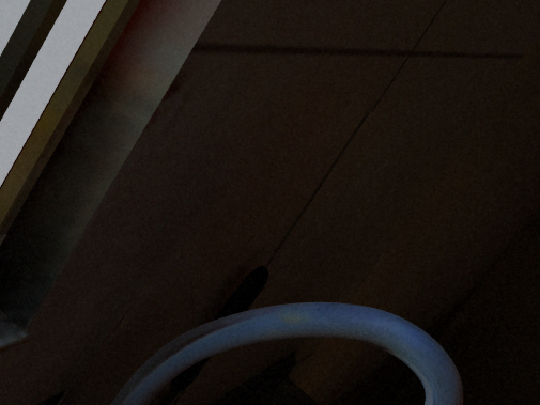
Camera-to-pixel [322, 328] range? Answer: approx. 0.627 m
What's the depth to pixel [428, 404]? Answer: approx. 0.612 m
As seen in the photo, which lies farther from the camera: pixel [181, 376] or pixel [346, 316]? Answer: pixel [181, 376]
